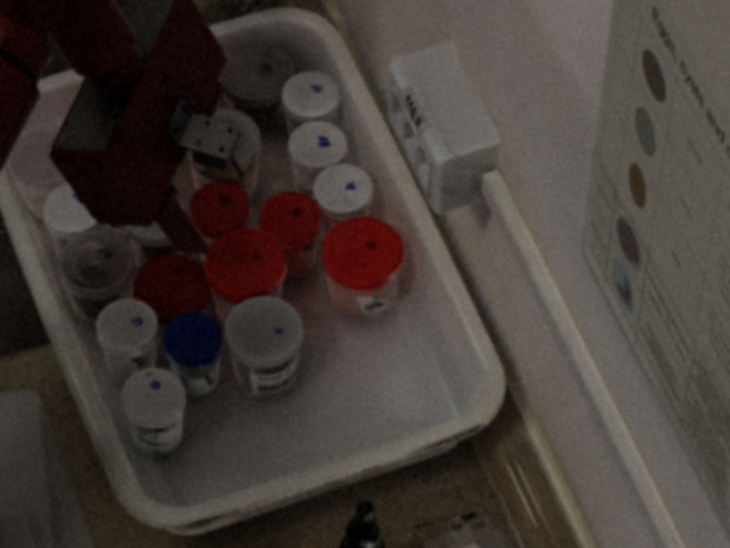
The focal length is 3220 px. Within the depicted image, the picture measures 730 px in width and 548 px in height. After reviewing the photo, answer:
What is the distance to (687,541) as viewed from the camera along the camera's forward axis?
75.80 inches

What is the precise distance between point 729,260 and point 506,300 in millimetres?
472

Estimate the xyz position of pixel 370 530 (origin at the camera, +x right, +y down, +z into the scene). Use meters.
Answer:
(0.003, 0.164, 2.068)

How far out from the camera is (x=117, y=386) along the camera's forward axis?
2235mm

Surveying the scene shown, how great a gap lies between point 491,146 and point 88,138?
258mm

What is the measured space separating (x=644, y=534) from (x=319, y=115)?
0.45 m

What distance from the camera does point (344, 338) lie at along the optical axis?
88.85 inches

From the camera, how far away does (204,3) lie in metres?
2.43

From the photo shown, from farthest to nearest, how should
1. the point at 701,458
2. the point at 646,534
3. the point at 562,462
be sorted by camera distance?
the point at 562,462 → the point at 646,534 → the point at 701,458

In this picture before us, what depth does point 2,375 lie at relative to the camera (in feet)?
7.36

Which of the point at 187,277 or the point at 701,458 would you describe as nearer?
the point at 701,458

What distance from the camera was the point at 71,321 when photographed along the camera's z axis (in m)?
2.25

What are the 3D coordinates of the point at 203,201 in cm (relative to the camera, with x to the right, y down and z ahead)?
(-11.3, -5.0, 225.4)

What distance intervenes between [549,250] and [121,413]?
14.20 inches

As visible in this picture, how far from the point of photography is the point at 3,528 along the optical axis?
2171 mm

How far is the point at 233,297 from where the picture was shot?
87.20 inches

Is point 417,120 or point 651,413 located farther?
point 417,120
